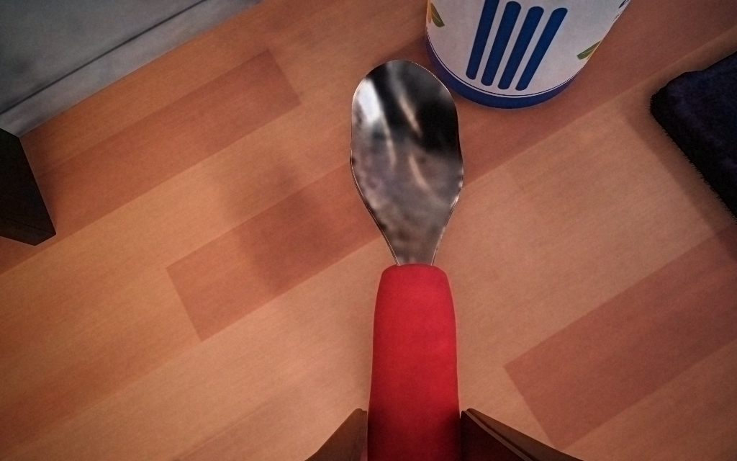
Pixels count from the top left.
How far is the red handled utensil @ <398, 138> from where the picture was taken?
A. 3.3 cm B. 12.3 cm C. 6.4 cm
B.

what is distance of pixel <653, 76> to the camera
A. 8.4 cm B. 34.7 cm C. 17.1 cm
C.

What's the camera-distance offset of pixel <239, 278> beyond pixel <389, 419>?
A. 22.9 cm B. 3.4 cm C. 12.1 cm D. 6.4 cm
D.

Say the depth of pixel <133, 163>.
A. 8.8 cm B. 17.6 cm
B.

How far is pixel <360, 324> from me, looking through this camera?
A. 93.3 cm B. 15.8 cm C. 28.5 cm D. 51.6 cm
B.

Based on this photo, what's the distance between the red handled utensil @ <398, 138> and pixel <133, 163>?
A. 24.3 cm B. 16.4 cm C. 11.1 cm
C.

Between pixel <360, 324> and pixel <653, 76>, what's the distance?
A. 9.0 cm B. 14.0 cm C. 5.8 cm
B.

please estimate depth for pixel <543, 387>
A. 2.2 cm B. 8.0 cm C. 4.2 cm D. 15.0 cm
D.

